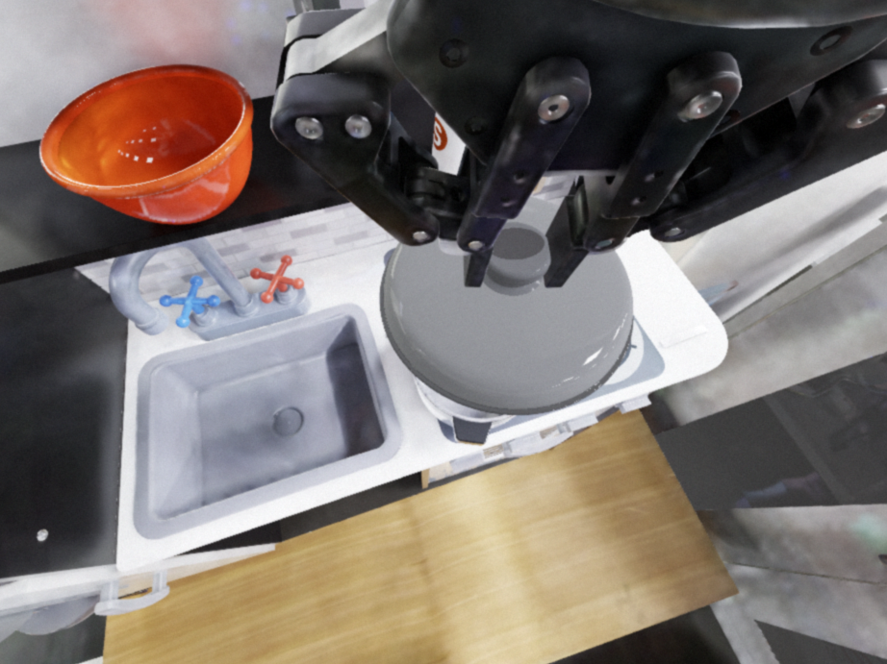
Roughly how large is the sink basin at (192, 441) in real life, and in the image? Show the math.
True size ≈ 25.7 cm
Edges: (134, 453), (387, 381)
Size in the image = √((387 − 134)² + (453 − 381)²) = 263 px
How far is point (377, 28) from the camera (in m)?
0.068
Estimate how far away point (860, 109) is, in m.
0.071
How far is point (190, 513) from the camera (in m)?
0.348
